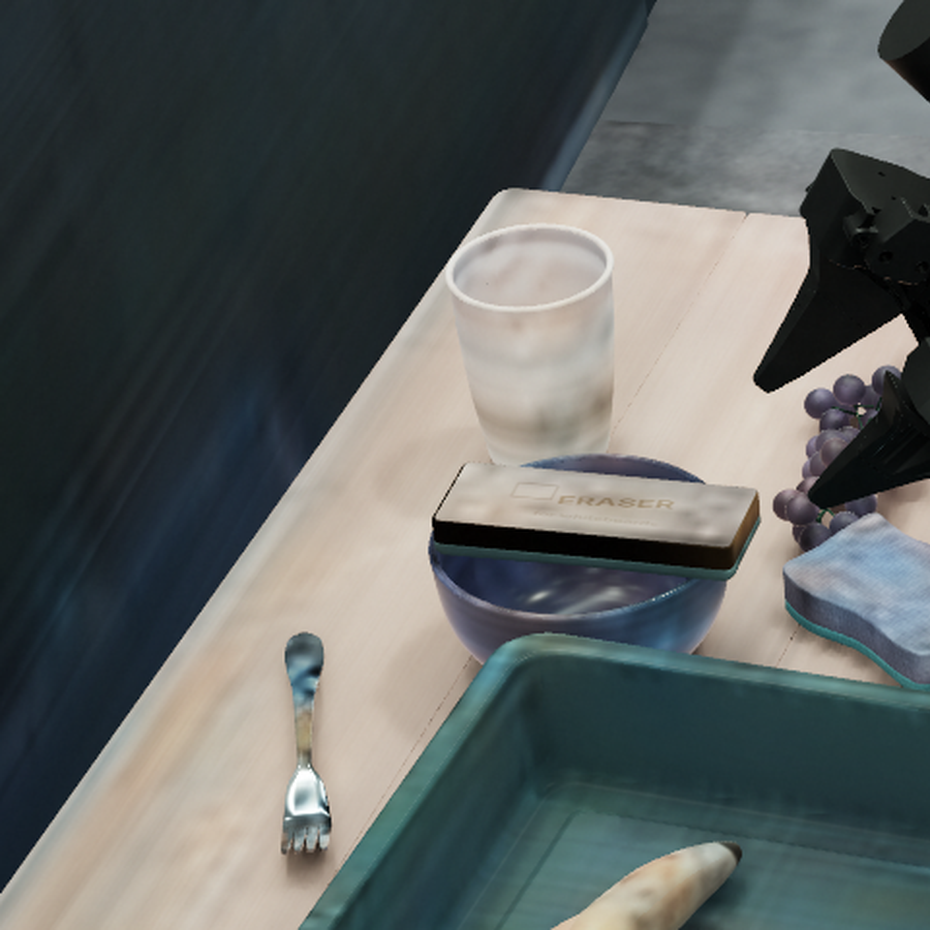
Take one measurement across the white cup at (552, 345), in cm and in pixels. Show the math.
Actual size ≈ 7.8 cm
Opposite edges: (459, 345), (614, 345)
Size in pixels = 614 - 459 = 155 px
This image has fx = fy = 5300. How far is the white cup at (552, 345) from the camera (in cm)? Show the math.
Distance = focal length · actual size / size in pixels = 5300 · 7.8 / 155 = 266.7 cm
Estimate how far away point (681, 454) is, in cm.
272.0
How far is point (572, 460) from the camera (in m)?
2.591
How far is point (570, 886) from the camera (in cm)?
240.9
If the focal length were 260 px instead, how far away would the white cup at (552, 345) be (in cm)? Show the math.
Distance = focal length · actual size / size in pixels = 260 · 7.8 / 155 = 13.1 cm
